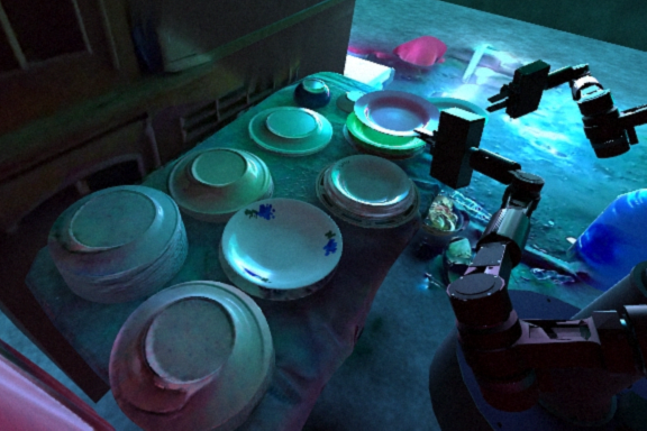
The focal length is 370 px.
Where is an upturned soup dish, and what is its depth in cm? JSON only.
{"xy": [221, 186], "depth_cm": 80.7}
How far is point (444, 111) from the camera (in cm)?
80.7
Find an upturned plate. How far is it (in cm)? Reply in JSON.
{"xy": [291, 122], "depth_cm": 106.8}
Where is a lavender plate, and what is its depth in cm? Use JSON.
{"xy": [400, 107], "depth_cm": 104.7}
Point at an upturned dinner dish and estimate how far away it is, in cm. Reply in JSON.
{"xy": [107, 237], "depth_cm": 66.6}
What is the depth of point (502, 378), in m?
0.434
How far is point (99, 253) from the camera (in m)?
0.647
